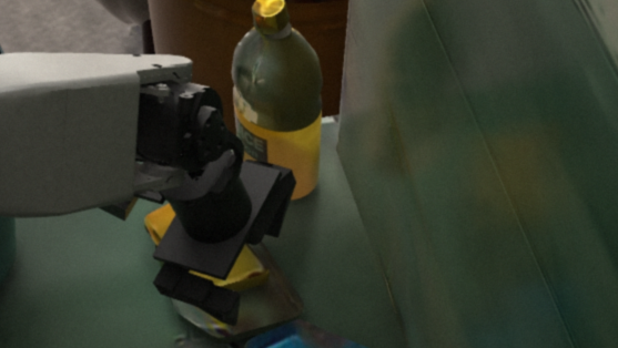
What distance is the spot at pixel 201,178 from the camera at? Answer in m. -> 0.96 m
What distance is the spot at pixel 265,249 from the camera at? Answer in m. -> 1.32 m
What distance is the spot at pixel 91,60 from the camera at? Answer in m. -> 0.89 m
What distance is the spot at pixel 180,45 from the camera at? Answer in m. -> 1.75 m
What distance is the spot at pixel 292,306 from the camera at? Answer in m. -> 1.29 m
